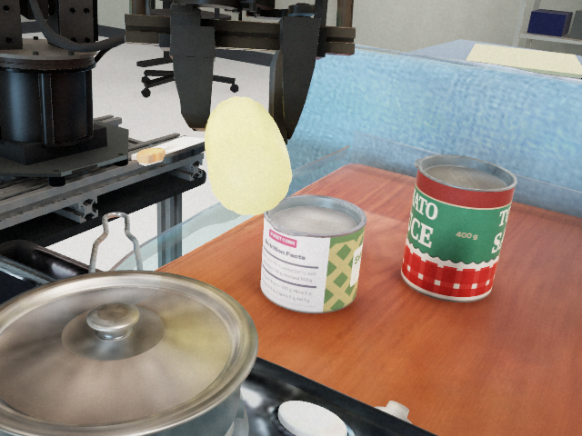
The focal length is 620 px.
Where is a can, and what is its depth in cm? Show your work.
Position in the image: (330, 250)
Edges: (262, 251), (360, 256)
Size in the image = √((360 − 262)² + (256 − 251)²) = 98 px
Real size ≈ 6.2 cm
Distance = focal length × real size ÷ size in the image = 620 × 6.2 ÷ 98 = 39.2 cm
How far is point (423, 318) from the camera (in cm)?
39.2
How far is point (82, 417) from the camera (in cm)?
18.1
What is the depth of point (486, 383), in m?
0.336
